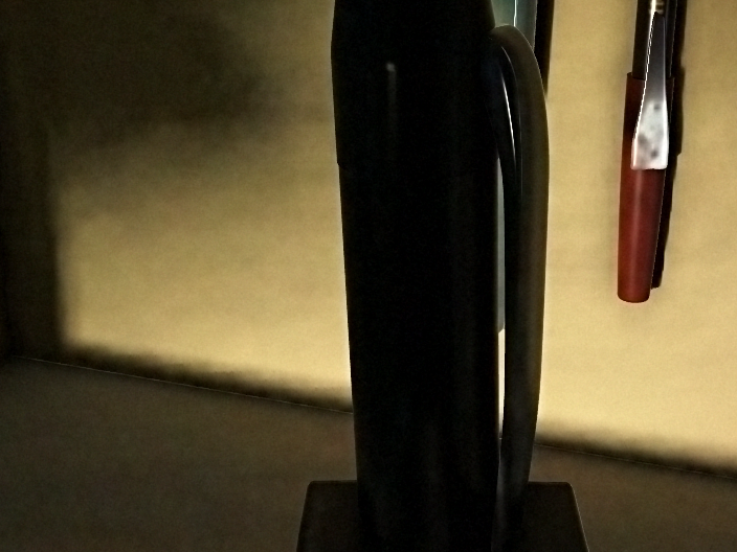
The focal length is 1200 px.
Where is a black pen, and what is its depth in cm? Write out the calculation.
Position in the image: (414, 187)
Endpoints: (345, 280), (545, 268)
Apparent span = sqrt((545 - 345)^2 + (280 - 268)^2) = 200 px
True span: about 1.5 cm
Distance = focal length * true span / apparent span = 1200 * 1.5 / 200 = 9.0 cm
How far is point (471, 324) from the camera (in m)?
0.088
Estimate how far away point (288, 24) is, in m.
0.302
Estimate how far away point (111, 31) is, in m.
0.316
